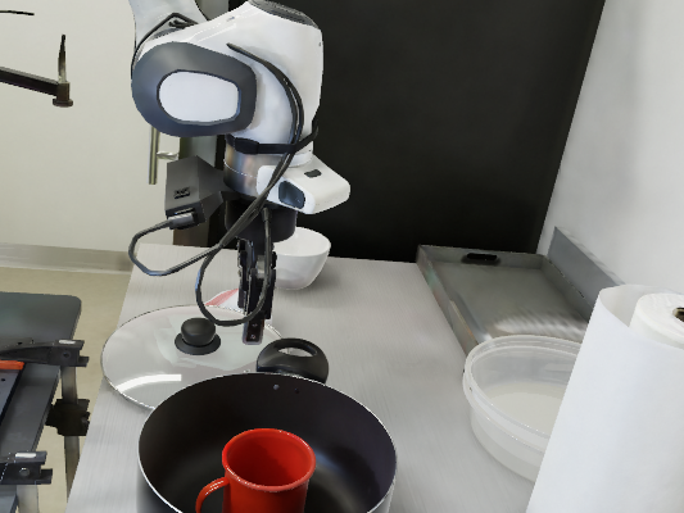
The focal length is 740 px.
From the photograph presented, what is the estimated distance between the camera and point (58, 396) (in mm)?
2384

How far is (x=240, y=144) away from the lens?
2.318 ft

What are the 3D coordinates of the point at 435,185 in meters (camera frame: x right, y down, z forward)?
(0.183, -0.140, 1.449)

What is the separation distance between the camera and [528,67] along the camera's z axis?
1.378m

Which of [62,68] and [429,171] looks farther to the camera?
[429,171]

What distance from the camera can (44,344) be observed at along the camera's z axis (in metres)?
0.838

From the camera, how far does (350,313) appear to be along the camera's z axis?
3.938 feet

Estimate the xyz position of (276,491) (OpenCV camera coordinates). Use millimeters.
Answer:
(-60, 217, 682)

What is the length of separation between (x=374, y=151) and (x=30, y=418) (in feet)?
2.699

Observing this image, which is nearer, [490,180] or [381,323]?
[381,323]

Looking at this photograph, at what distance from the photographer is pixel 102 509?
28.97 inches

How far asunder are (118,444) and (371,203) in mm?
758

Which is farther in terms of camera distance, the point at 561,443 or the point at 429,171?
the point at 429,171

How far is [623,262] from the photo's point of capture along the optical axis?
4.042ft

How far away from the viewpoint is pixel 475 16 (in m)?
1.327

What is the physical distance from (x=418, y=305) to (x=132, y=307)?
1.541 ft

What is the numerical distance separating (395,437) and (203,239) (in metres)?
0.668
